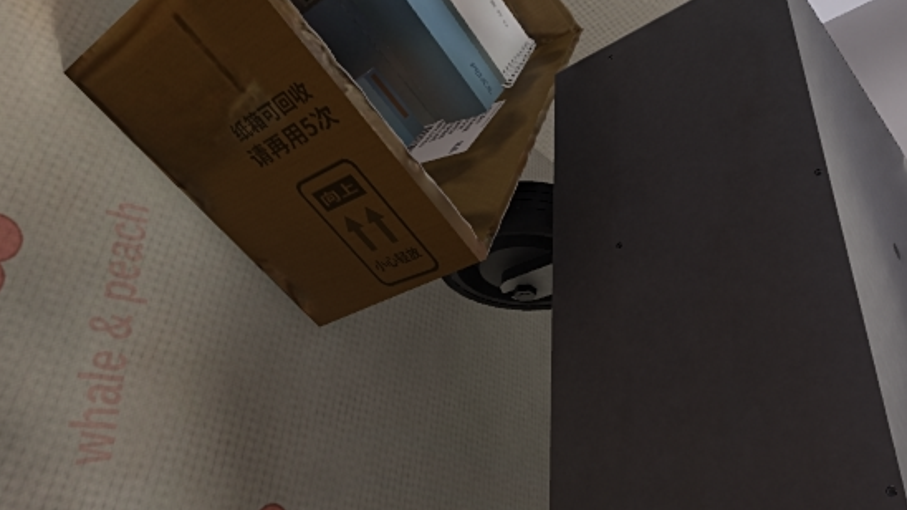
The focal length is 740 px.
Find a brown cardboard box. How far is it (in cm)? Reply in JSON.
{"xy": [184, 100], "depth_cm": 48.2}
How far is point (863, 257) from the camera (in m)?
0.405
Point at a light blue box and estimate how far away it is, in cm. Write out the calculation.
Location: (442, 78)
Edges: (398, 59), (453, 18)
Apparent size = sqrt((453 - 398)^2 + (59 - 18)^2) = 69 px
Physical size: about 5.8 cm
Distance from the camera = focal length * physical size / apparent size = 740 * 5.8 / 69 = 62.2 cm
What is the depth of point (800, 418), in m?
0.356
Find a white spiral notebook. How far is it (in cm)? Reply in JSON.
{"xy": [480, 25], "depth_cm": 64.7}
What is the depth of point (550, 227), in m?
0.606
